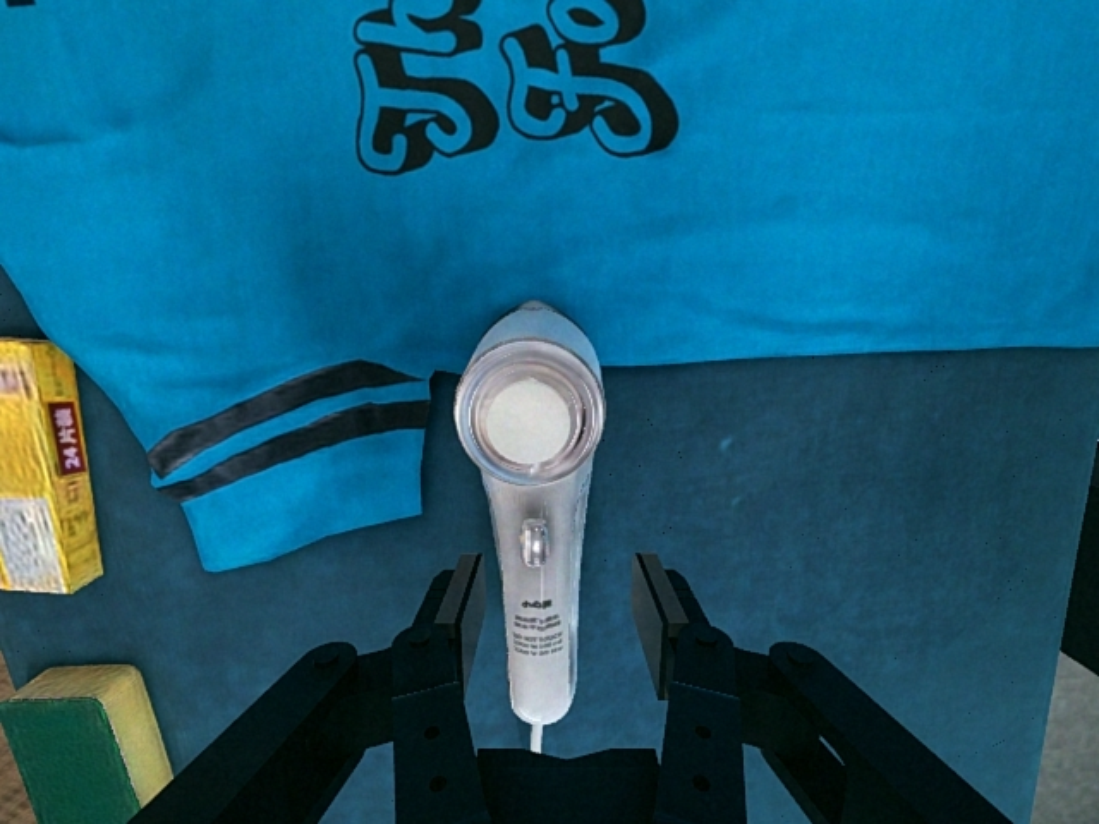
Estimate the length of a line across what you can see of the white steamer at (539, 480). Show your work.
Actual span ≈ 20.0 cm
Edge pixels: (515, 306), (571, 702)
Apparent span = √((571 - 515)² + (702 - 306)²) = 400 px
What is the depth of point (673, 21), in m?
0.228
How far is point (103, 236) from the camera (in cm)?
24.6
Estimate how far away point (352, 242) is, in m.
0.252
